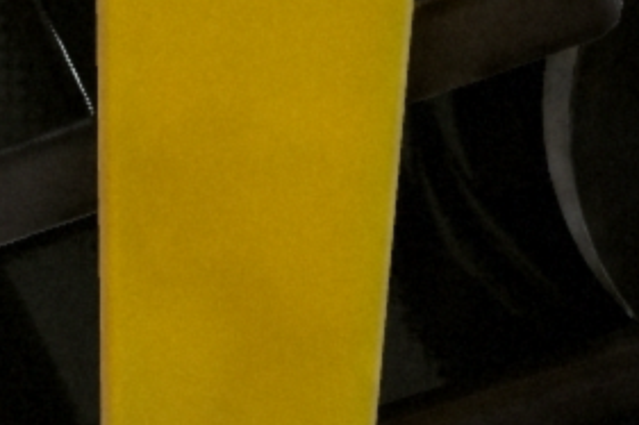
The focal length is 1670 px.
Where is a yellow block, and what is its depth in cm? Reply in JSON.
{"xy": [226, 117], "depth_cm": 14.7}
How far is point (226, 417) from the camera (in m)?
0.163
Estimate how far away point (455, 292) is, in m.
0.268
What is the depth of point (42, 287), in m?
0.244
